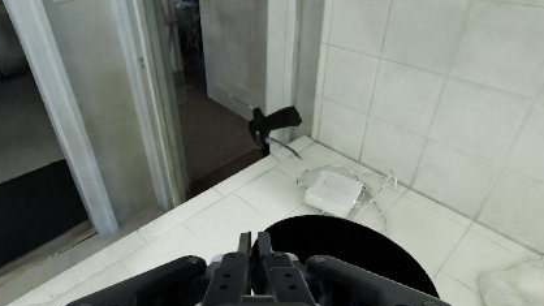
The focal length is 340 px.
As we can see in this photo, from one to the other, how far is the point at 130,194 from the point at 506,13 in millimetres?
1668

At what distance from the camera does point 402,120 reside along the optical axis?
1.984ft

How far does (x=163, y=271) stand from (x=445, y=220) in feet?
1.858

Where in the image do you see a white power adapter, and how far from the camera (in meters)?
(336, 199), 0.578 meters

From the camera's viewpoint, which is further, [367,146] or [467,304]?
[367,146]

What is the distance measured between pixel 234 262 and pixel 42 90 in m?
1.471

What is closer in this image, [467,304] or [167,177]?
[467,304]

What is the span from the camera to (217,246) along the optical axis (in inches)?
20.80

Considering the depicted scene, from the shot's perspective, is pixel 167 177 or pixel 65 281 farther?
pixel 167 177

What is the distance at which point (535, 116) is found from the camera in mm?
468

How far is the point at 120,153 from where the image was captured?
1549mm

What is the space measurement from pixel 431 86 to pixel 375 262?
1.369 ft

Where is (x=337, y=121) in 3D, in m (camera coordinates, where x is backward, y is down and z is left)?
(-0.710, -0.066, -0.134)

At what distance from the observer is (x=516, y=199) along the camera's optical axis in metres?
0.531

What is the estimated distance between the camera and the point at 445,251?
536 mm

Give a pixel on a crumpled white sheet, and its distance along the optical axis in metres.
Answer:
(525, 294), 0.466 metres

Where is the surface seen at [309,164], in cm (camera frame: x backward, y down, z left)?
(-70.5, 2.3, -7.4)

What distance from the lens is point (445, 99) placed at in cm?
53.8

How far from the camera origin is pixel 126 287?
12.1 cm
